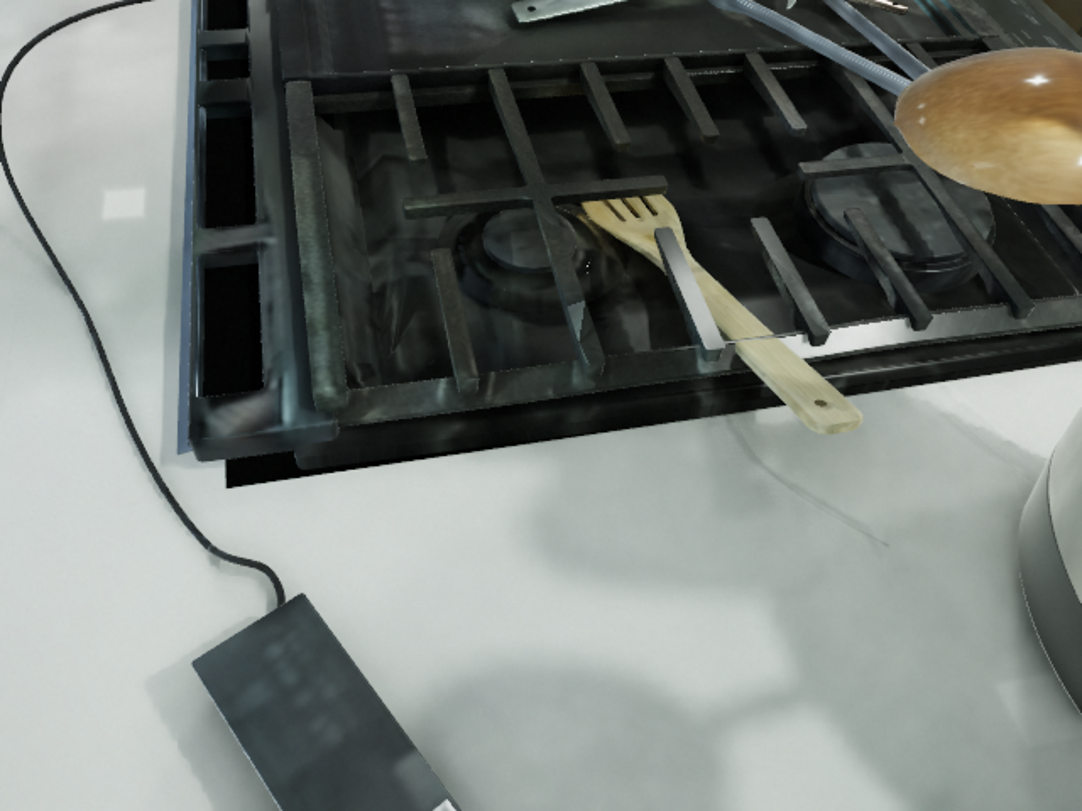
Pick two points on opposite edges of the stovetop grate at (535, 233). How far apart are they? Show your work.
Real size ≈ 37.3 cm
Edge pixels: (299, 256), (951, 195)
Size in pixels = √((951 - 299)² + (256 - 195)²) = 655 px
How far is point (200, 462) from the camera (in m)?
0.430
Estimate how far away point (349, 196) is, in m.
0.571
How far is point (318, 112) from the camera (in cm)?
58.4
